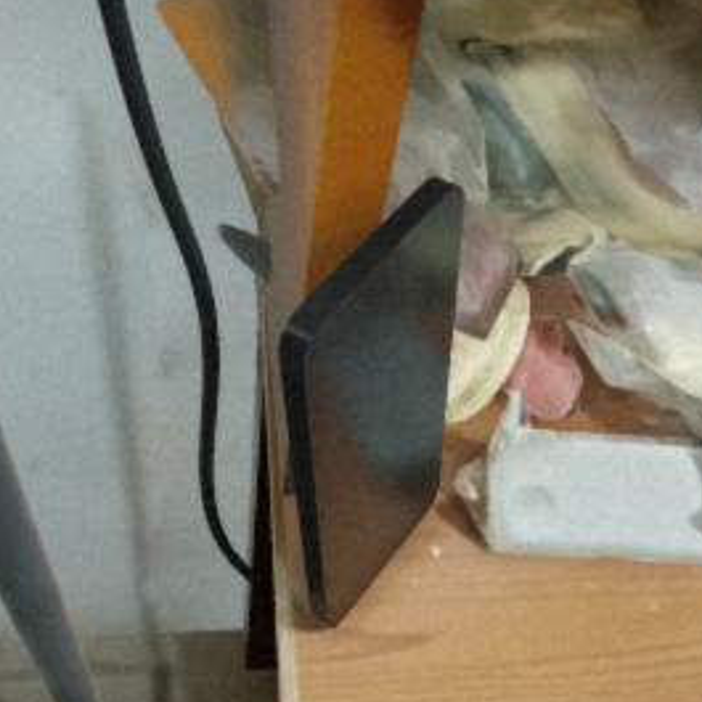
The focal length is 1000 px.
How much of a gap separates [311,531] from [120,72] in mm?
150

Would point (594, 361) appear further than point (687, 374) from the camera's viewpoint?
Yes

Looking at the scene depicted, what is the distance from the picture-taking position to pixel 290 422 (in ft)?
0.91

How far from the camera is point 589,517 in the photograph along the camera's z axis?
40.1 cm

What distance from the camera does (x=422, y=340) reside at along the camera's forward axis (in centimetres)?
31.4

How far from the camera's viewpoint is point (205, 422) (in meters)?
0.36

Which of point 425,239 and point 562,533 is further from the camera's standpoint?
point 562,533

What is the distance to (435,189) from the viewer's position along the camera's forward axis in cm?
28.4

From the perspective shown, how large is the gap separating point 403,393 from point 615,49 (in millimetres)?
206

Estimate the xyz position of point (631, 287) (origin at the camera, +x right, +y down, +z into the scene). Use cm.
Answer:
(11.2, -2.4, 42.1)

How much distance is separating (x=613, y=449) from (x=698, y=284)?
7.5 centimetres

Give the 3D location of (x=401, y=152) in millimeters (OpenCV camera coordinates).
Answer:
(17, -70, 379)

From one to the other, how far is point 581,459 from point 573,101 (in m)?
0.14

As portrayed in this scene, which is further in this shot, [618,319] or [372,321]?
[618,319]

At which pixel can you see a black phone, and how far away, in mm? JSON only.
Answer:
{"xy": [345, 406], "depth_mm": 286}

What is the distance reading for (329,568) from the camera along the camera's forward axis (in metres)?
0.33

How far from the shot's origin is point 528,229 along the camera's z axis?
0.45 meters

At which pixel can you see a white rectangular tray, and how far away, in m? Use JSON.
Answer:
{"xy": [560, 507], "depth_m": 0.401}

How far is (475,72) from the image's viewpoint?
0.43 meters
